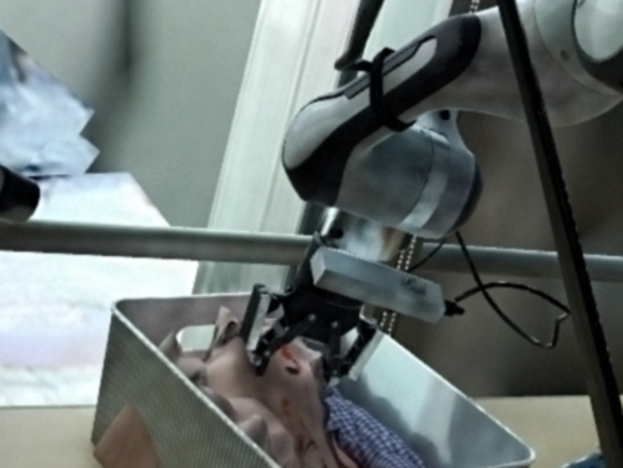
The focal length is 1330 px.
Input: From where the camera sits, does the surface at x=304, y=299 lie nearer than the surface at x=505, y=17?
Output: No.
Input: Between the surface at x=409, y=169 and the surface at x=123, y=347, how much farther out is the latter? Use m. Reply in plain English.
Output: The additional distance from the camera to the surface at x=123, y=347, beyond the surface at x=409, y=169, is 0.192 m.
Input: How much distance separates the camera from the surface at x=354, y=111? Use m. Reply in plain English.
Output: From the viewpoint of this photo, the surface at x=354, y=111 is 1.121 m away.
